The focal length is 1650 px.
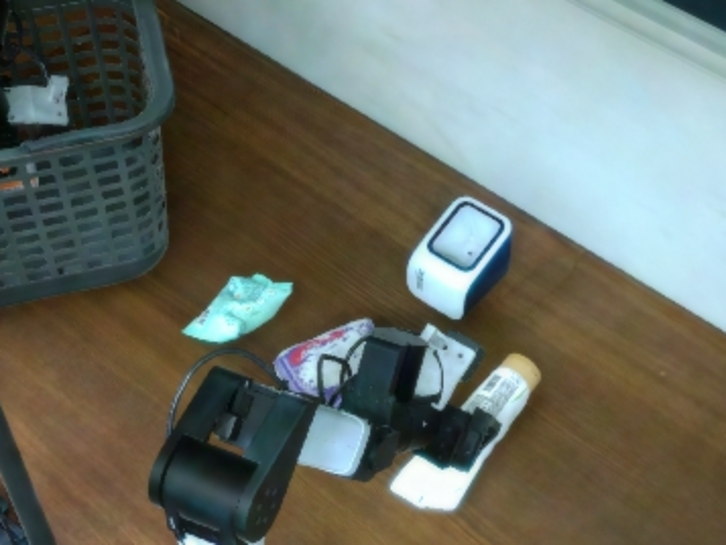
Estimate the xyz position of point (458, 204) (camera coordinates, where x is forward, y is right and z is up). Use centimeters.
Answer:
(199.5, 11.6, 8.3)

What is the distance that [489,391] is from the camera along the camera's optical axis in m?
1.847

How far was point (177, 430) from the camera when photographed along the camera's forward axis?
1324 millimetres

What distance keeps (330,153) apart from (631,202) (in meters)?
0.457

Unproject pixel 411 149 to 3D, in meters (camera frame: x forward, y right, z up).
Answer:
(2.198, 0.065, 0.164)

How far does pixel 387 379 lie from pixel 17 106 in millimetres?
688

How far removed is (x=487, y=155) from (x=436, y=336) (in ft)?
1.576

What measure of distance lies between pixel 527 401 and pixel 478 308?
0.516ft

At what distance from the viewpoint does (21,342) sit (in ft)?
6.576

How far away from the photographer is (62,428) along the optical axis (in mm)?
1908

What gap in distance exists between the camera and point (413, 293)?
2.008 meters

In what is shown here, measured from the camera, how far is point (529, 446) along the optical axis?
1841mm

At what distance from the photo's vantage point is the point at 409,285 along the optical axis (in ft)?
6.578

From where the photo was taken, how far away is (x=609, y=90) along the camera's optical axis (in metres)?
1.846
